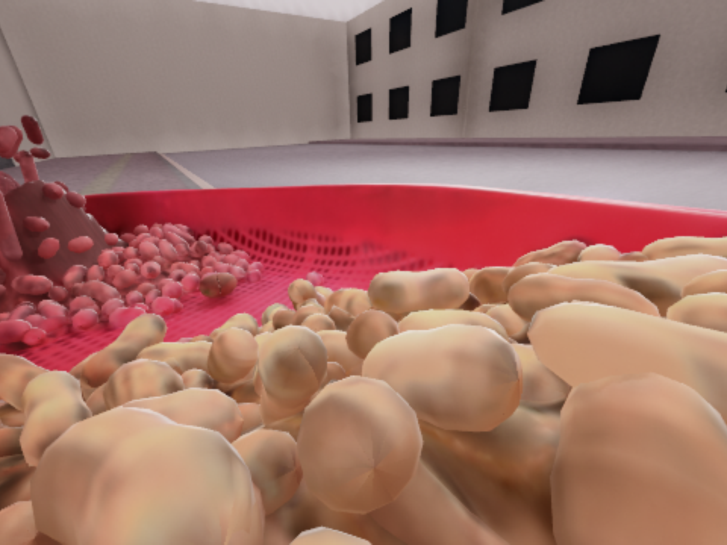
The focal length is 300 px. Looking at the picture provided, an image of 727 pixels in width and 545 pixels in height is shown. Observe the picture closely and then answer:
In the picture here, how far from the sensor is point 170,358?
0.085 metres

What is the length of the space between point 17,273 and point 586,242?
27.3 cm

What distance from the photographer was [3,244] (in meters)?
0.150

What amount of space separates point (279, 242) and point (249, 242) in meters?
0.026

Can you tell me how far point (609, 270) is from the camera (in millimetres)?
68

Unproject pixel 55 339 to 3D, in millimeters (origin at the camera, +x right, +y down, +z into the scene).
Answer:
(-149, 32, 139)

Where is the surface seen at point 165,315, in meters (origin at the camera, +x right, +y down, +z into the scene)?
(-0.105, 0.022, 0.155)

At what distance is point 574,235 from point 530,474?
0.112m

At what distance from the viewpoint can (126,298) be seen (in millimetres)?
165

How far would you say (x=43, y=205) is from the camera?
165 mm

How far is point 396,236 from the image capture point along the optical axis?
19.2cm

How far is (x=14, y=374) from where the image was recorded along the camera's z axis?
0.069 m

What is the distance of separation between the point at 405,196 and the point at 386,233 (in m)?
0.026

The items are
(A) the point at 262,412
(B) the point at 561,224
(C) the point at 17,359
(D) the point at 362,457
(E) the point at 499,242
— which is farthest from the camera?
(E) the point at 499,242

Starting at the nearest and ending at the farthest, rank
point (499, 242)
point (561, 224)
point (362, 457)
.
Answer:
point (362, 457) < point (561, 224) < point (499, 242)

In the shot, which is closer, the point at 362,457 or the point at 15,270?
the point at 362,457

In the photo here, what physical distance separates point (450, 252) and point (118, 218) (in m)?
0.252

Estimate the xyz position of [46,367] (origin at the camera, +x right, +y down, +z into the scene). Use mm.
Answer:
(-133, 39, 120)

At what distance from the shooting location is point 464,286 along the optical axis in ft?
0.256

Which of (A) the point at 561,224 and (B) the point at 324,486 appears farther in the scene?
(A) the point at 561,224

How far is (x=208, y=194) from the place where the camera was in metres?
0.236

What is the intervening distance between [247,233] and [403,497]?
232mm

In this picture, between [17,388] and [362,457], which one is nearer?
[362,457]
